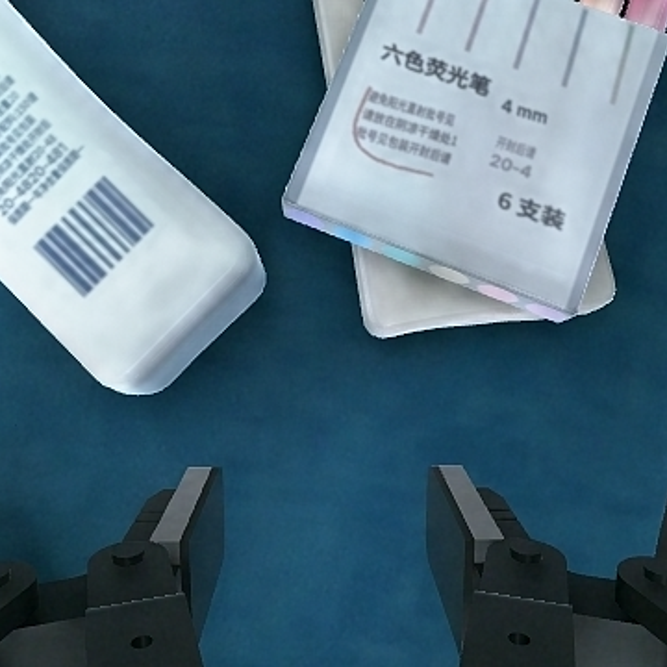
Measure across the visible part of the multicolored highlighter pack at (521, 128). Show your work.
Actual size ≈ 9.4 cm
Endpoints: (337, 65), (627, 165)
Size in pixels = √((627 - 337)² + (165 - 65)²) = 307 px
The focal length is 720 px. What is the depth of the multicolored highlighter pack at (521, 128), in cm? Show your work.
Depth = focal length · actual size / size in pixels = 720 · 9.4 / 307 = 22.0 cm
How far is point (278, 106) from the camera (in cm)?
25.7
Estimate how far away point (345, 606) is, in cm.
23.4
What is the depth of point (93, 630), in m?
0.083
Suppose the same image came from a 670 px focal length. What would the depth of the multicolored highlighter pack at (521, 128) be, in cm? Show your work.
Depth = focal length · actual size / size in pixels = 670 · 9.4 / 307 = 20.5 cm
